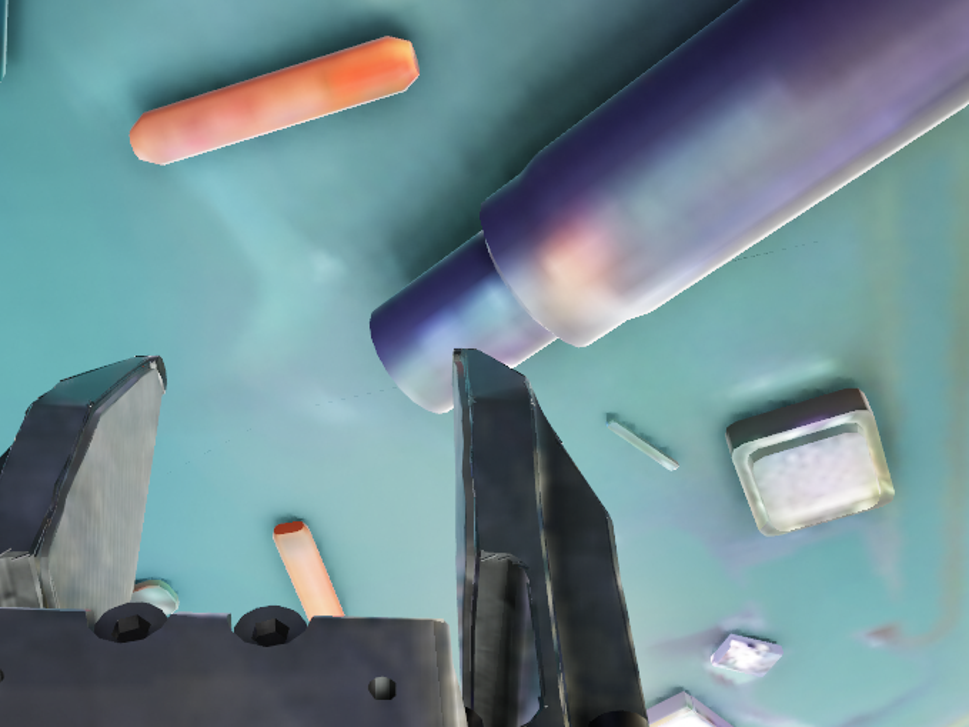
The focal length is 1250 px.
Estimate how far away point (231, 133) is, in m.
0.198
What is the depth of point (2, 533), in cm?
12.1
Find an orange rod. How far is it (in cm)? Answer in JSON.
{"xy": [280, 92], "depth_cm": 19.5}
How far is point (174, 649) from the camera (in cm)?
8.5
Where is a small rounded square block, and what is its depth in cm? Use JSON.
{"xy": [817, 450], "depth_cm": 24.5}
